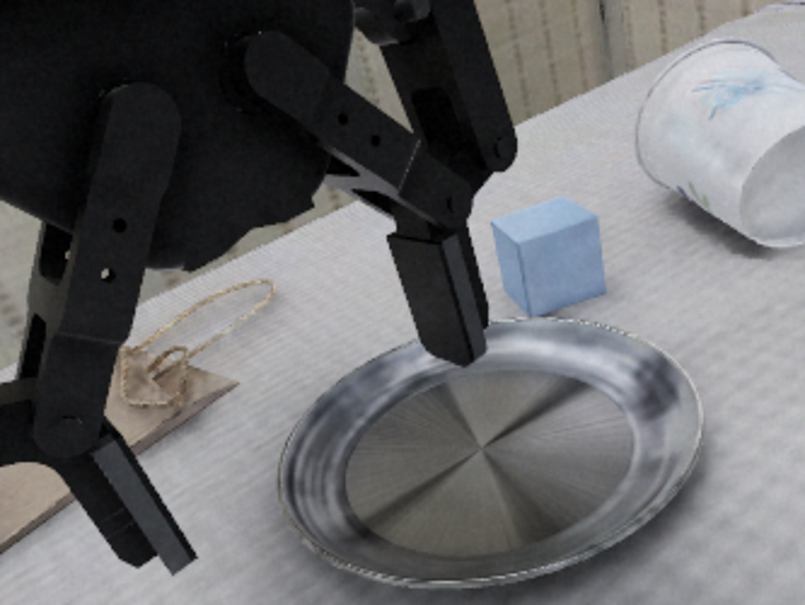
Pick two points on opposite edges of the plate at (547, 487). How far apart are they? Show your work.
Actual span ≈ 13.4 cm
Edges: (280, 506), (700, 401)
Span in pixels = √((700 - 280)² + (506 - 401)²) = 433 px
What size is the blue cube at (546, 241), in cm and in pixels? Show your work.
Actual span ≈ 4.8 cm
Edges: (535, 205), (567, 307)
Span in pixels = √((567 - 535)² + (307 - 205)²) = 107 px
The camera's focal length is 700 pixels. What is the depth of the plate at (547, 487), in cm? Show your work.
Distance from the camera = focal length · actual span / span in pixels = 700 · 13.4 / 433 = 21.7 cm
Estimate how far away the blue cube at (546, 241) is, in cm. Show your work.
Distance from the camera = focal length · actual span / span in pixels = 700 · 4.8 / 107 = 31.4 cm
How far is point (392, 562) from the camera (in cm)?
20.2
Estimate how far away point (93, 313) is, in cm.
12.4
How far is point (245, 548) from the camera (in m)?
0.228
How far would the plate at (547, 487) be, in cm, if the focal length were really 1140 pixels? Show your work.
Distance from the camera = focal length · actual span / span in pixels = 1140 · 13.4 / 433 = 35.3 cm
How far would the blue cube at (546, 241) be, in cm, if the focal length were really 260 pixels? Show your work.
Distance from the camera = focal length · actual span / span in pixels = 260 · 4.8 / 107 = 11.7 cm
